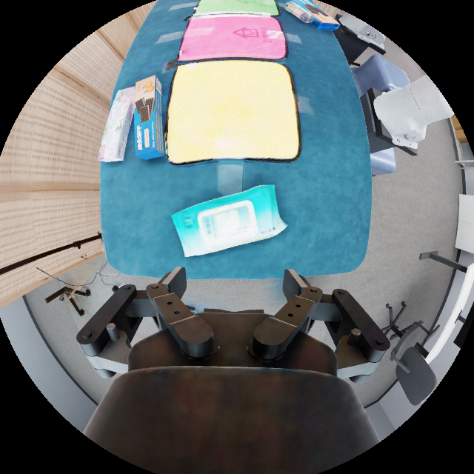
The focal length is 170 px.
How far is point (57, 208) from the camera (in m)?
0.54
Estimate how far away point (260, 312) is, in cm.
8.1
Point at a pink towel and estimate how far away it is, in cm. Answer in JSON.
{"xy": [195, 49], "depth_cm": 25.6}
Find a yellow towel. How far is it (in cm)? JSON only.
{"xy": [246, 110], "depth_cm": 30.3}
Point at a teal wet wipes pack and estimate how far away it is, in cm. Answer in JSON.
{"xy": [228, 212], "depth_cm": 30.2}
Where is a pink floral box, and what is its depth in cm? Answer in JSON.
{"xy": [123, 121], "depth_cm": 27.0}
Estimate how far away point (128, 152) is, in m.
0.32
